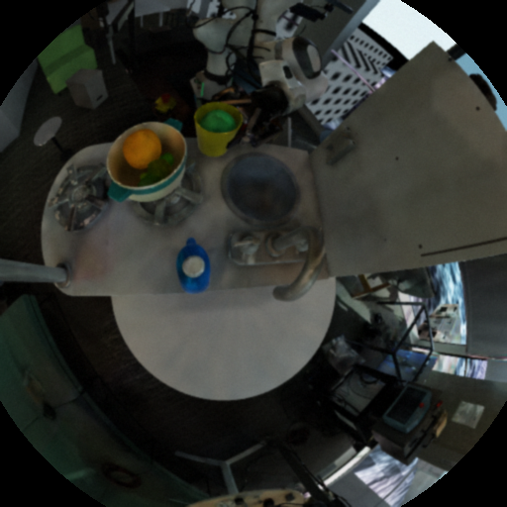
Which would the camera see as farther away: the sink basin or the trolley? the trolley
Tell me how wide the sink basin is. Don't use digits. sixteen centimetres
